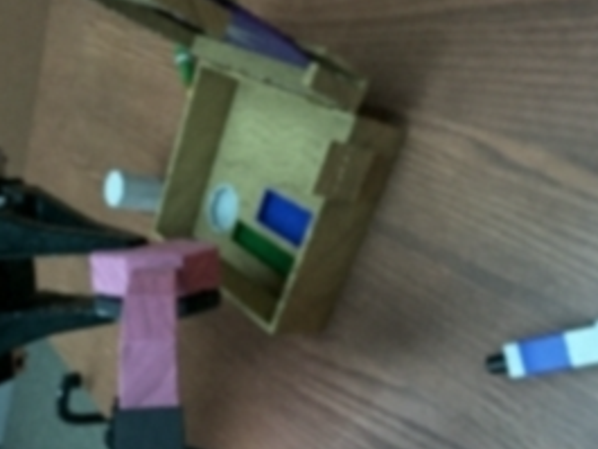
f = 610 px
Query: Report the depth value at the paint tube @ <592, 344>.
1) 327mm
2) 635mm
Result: 1
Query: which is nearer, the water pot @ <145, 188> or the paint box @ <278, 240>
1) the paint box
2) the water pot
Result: 1
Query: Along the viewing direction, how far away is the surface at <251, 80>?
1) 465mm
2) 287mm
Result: 1
